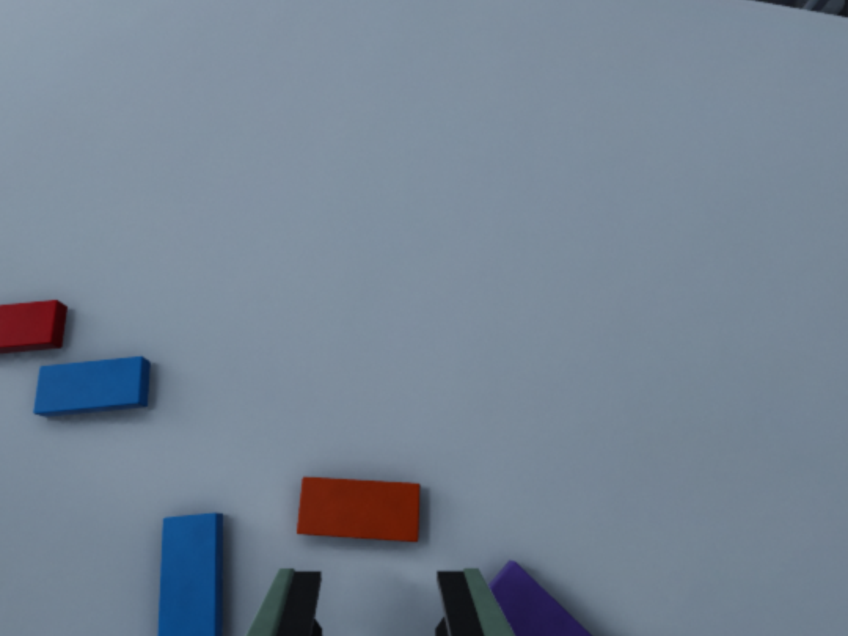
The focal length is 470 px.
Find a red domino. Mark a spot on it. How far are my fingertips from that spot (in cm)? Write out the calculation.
Where the fingertips would meet: pixel (378, 605), depth ≈ 13.4 cm
Red domino: pixel (33, 319), depth ≈ 20.3 cm
Forward = object depth − fingertip depth = 20.3 − 13.4 = 6.9 cm
Right of the fingertips ≈ -14.8 cm
Down from the fingertips ≈ -8.9 cm
Distance = √(forward² + right² + down²) = √(6.9² + (-14.8)² + (-8.9)²) = 18.6 cm
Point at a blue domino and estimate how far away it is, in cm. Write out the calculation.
Position in the image: (201, 567)
Edge pixels: (160, 581), (222, 581)
Size in pixels = 222 − 160 = 62 px
Actual size ≈ 2.2 cm
Distance from the camera = focal length × actual size / size in pixels = 470 × 2.2 / 62 = 16.7 cm
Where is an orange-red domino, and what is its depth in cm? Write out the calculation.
Position in the image: (332, 501)
Edge pixels: (300, 505), (418, 512)
Size in pixels = √((418 − 300)² + (512 − 505)²) = 118 px
Actual size ≈ 4.3 cm
Distance from the camera = focal length × actual size / size in pixels = 470 × 4.3 / 118 = 17.1 cm
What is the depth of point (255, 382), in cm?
19.6
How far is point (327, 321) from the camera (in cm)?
20.3
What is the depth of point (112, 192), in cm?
23.0
